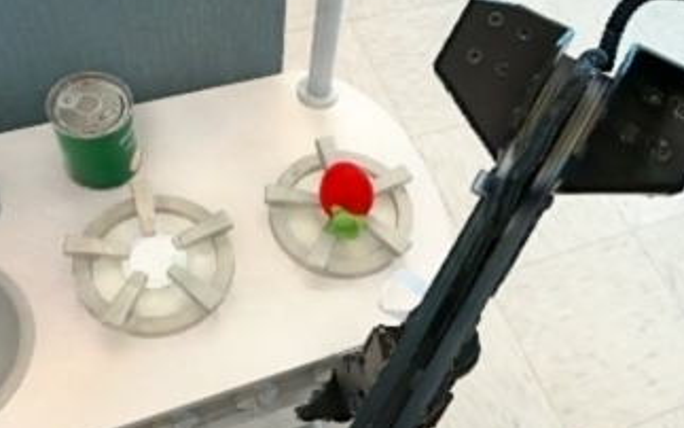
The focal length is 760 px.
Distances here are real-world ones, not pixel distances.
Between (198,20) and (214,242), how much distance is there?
0.20 m

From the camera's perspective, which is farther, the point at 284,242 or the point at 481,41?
the point at 284,242

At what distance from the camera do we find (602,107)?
0.26 metres

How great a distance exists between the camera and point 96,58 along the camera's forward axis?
686 millimetres

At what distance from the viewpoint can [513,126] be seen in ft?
0.86

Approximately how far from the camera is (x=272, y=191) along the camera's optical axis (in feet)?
2.20

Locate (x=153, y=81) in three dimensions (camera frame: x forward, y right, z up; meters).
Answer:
(0.735, -0.180, 0.126)

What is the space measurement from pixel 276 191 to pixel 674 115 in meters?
0.43

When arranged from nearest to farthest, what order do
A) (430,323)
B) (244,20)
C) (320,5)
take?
(430,323)
(320,5)
(244,20)

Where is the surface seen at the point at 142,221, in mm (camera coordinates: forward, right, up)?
(640, -167, -6)

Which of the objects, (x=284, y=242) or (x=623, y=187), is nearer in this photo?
(x=623, y=187)

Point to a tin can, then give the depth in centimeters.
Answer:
[98,107], 63.0 centimeters

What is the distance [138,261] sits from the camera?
63.2cm

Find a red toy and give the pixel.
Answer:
(342,189)

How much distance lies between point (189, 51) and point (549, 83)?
0.52m

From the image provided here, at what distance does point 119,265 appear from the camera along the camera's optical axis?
2.090 ft

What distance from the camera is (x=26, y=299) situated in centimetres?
61.5

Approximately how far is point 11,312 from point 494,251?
19.60 inches

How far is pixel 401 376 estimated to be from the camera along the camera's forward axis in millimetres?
259
